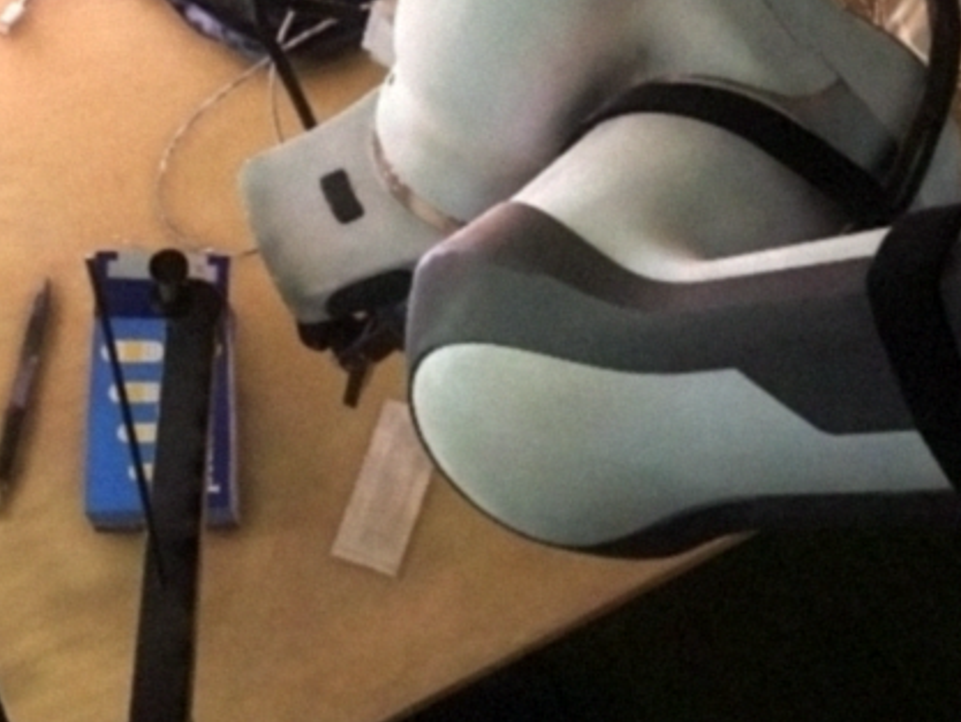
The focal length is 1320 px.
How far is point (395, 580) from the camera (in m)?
0.671
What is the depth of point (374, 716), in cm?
63.9
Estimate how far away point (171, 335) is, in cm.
54.8
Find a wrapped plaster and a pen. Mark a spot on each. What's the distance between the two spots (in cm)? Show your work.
Wrapped plaster: pixel (388, 485), depth: about 69.3 cm
Pen: pixel (1, 450), depth: about 68.7 cm
Gap across the image: about 20.2 cm
Depth gap = 69.3 - 68.7 = 0.6 cm
Straight-line distance = sqrt(gap across the image^2 + depth gap^2) = sqrt(20.2^2 + 0.6^2) = 20.2 cm
